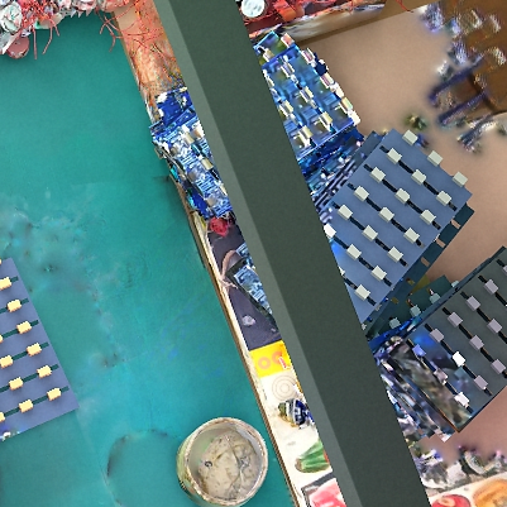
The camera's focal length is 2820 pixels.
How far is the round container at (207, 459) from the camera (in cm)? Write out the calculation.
Real size ≈ 9.5 cm
Edge pixels: (188, 497), (256, 430)
Size in the image = √((256 - 188)² + (497 - 430)²) = 95 px
Distance = focal length · real size / size in the image = 2820 · 9.5 / 95 = 282.0 cm
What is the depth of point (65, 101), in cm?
281.9
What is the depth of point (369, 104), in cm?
281.8
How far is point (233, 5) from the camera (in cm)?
191.4
